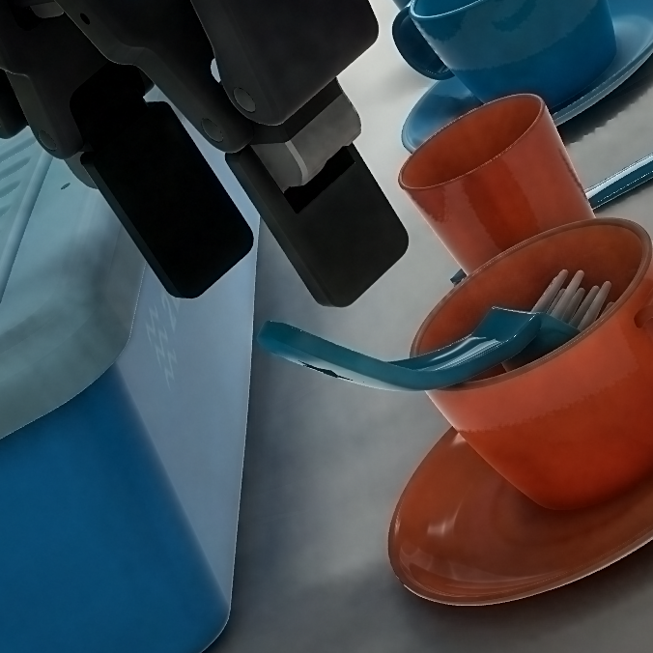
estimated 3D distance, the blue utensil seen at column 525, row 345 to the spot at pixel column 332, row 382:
15.2 cm.
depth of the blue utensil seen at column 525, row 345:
48.4 cm.
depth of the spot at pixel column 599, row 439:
47.9 cm.
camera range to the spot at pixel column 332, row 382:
63.0 cm.
